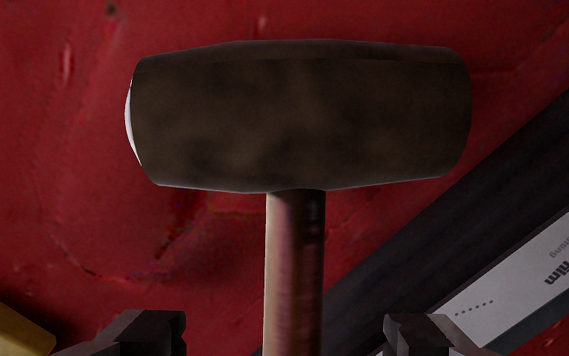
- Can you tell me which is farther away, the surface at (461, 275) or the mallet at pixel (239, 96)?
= surface at (461, 275)
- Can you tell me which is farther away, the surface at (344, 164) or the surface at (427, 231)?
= surface at (427, 231)
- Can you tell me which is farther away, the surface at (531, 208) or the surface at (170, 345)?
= surface at (531, 208)
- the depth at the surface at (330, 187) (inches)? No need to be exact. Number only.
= 5
